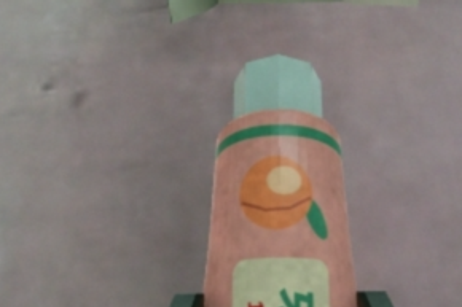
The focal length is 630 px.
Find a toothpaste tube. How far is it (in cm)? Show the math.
Pixel: (277, 167)
Opposite edges: (207, 256), (352, 256)
Size in the image = 352 - 207 = 145 px
True size ≈ 3.6 cm
Depth = focal length · true size / size in the image = 630 · 3.6 / 145 = 15.6 cm
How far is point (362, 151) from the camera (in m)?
0.347
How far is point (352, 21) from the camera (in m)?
0.376
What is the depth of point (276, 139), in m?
0.156
